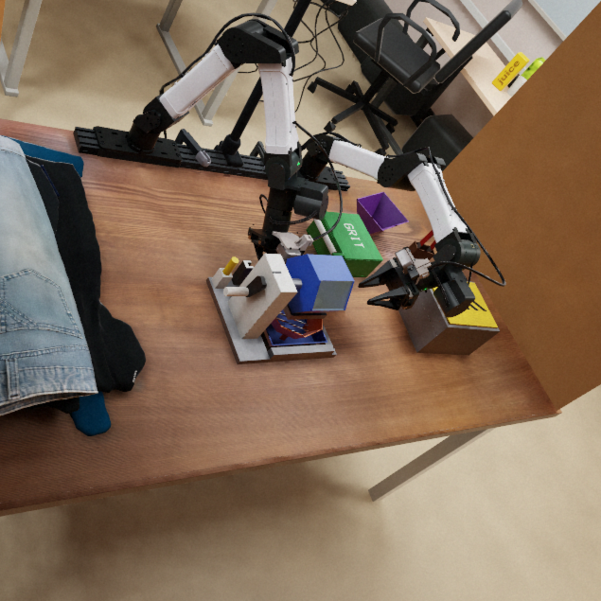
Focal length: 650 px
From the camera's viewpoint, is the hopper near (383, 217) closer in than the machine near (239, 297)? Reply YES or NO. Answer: NO
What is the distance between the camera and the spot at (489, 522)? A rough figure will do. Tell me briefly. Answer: About 8 ft from the camera.
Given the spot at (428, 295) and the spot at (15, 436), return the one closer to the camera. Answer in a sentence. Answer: The spot at (15, 436) is nearer.
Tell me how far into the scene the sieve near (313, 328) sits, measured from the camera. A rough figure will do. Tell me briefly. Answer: Looks like 5 ft.
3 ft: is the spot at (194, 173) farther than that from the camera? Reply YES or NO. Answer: YES
